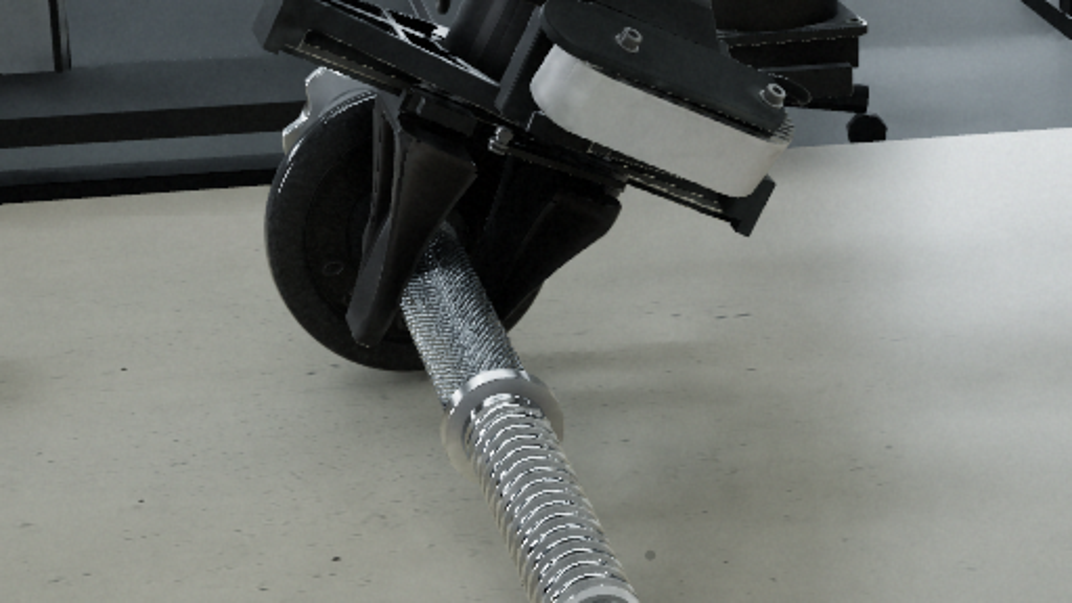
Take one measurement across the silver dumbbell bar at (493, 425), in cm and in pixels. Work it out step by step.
Physical span ≈ 3.3 cm
Endpoints: (444, 446), (556, 400)
Apparent span = √((556 − 444)² + (446 − 400)²) = 121 px
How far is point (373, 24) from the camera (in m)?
0.88
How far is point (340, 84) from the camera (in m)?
1.02
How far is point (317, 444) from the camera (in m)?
0.90
